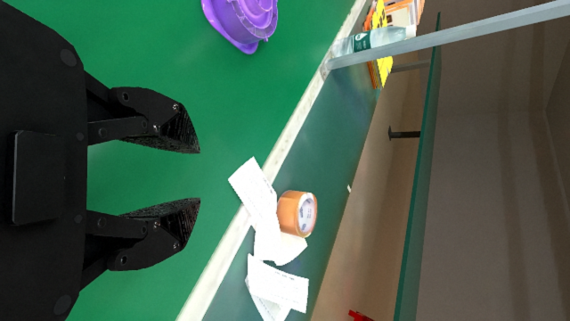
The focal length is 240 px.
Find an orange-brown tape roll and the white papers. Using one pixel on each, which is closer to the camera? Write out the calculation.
Orange-brown tape roll: pixel (292, 216), depth ≈ 51.0 cm
White papers: pixel (264, 285), depth ≈ 44.5 cm
Depths: 44.5 < 51.0
Closer to the camera: white papers
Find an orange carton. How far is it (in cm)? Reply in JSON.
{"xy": [411, 8], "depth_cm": 107.1}
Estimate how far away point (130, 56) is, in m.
0.298
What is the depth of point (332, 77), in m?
0.763
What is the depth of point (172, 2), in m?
0.339
